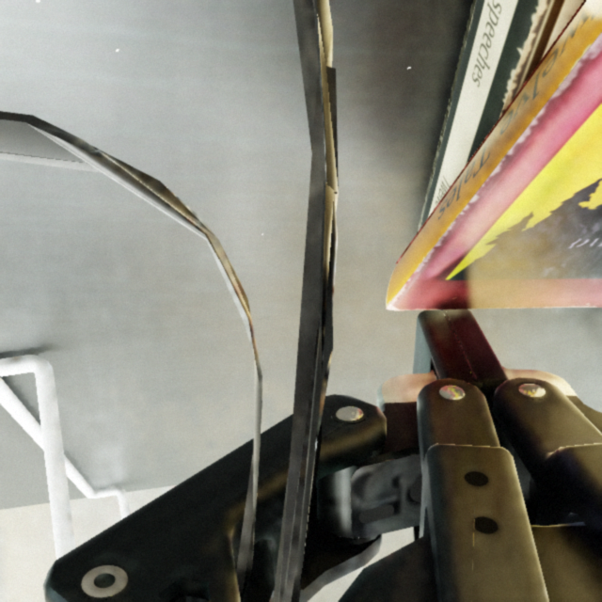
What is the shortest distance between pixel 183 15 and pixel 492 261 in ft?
0.24

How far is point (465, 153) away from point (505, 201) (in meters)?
0.02

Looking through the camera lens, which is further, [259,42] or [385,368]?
[385,368]

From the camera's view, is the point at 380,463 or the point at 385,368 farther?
the point at 385,368

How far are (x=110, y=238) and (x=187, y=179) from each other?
0.084 ft

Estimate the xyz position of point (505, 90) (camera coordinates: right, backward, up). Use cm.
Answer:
(3.2, -11.2, 3.3)

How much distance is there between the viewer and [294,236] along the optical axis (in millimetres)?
171

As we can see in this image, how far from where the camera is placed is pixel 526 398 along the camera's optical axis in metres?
0.12

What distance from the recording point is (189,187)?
143 mm

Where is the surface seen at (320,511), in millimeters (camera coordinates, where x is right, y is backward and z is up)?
(3, -121, -36)

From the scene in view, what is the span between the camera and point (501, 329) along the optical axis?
0.28 metres

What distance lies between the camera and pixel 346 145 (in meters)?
0.14

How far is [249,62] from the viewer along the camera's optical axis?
0.374ft

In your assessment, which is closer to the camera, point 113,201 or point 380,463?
point 380,463

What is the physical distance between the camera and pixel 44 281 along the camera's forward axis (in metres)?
0.17

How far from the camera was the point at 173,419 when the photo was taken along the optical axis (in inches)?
11.60

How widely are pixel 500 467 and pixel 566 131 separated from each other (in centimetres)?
4.7
